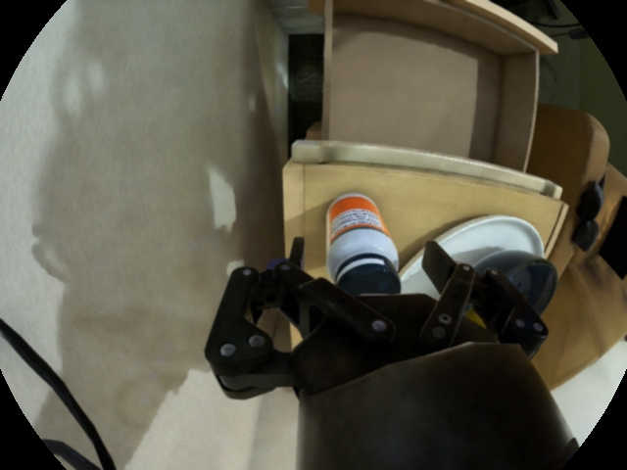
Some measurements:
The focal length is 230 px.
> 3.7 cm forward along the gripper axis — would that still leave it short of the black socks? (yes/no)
Yes
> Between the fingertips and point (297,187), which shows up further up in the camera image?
Point (297,187)
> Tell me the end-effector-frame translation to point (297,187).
5.4 cm to the left, 3.0 cm up, 5.1 cm forward
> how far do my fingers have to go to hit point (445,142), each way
17.9 cm to the right, 8.4 cm up, 22.2 cm forward
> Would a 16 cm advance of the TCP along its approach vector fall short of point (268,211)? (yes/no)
Yes
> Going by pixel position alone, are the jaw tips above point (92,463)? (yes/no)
Yes
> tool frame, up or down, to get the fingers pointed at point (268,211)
Down
